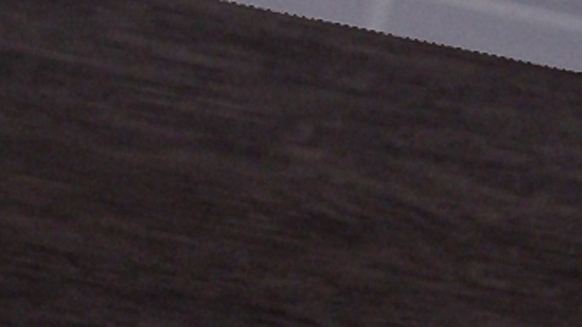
How far would I have to move to get from the spot at pixel [315, 101] to the spot at pixel [245, 276] in a straight line (inches)?
2.7
Report the depth value at the spot at pixel [234, 120]. (in inches)
13.3
Tell me the distance from the camera to the spot at pixel [245, 276]. (in inches)
14.8
Which lies at the greater depth: the spot at pixel [34, 261] or the spot at pixel [315, 101]?
spot at pixel [34, 261]
What's the depth to the spot at pixel [243, 245] (inches)?
14.4
At what distance from the camera does the spot at pixel [349, 122] appear (inches)?
13.1
